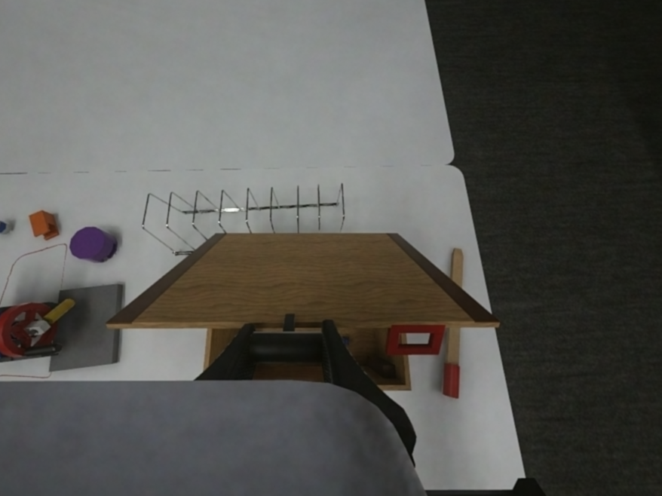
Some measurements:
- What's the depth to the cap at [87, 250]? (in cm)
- about 39.5 centimetres
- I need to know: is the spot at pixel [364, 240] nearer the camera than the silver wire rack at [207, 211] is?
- yes
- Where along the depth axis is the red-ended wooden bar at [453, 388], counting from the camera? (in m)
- about 0.398 metres
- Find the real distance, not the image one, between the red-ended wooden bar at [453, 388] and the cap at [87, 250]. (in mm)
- about 640 millimetres
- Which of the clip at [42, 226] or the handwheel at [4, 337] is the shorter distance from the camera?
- the handwheel
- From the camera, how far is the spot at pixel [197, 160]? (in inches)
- about 19.5 inches
